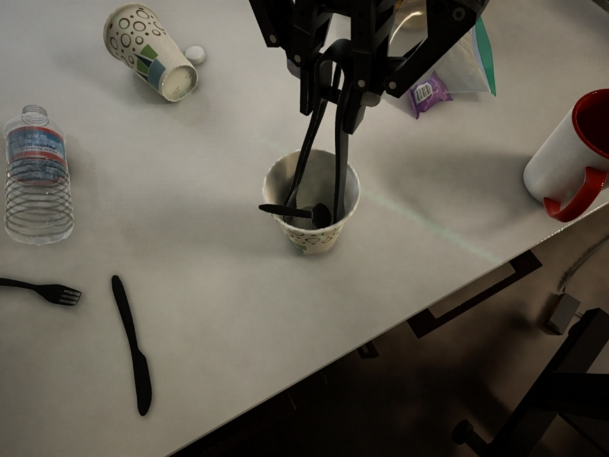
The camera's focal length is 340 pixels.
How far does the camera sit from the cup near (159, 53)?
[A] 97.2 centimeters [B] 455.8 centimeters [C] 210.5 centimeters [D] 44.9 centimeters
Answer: [D] 44.9 centimeters
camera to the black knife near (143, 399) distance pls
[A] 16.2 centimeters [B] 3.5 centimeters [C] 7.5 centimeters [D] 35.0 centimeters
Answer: [D] 35.0 centimeters
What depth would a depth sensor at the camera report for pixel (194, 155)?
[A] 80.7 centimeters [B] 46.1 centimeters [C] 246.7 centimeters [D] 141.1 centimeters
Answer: [B] 46.1 centimeters
